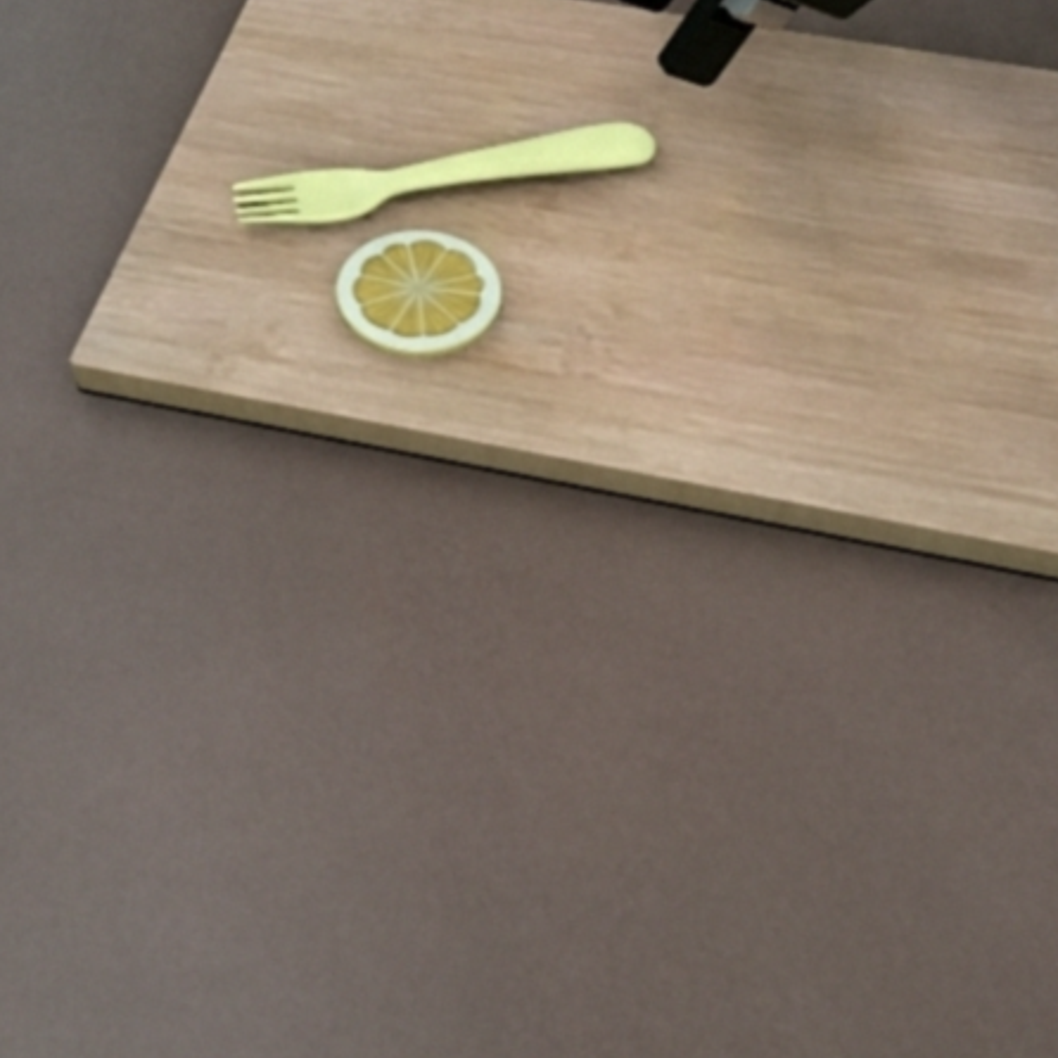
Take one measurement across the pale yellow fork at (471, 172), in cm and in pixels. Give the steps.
Real size: about 15.8 cm
Opposite edges: (235, 210), (654, 143)
Size in the image = sqrt((654 - 235)^2 + (210 - 143)^2) = 424 px
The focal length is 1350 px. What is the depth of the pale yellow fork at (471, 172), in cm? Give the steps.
Distance = focal length * real size / size in the image = 1350 * 15.8 / 424 = 50.3 cm
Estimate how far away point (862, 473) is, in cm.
43.0
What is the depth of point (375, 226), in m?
0.489
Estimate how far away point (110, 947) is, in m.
0.361
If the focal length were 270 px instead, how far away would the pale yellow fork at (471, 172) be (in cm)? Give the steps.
Distance = focal length * real size / size in the image = 270 * 15.8 / 424 = 10.1 cm
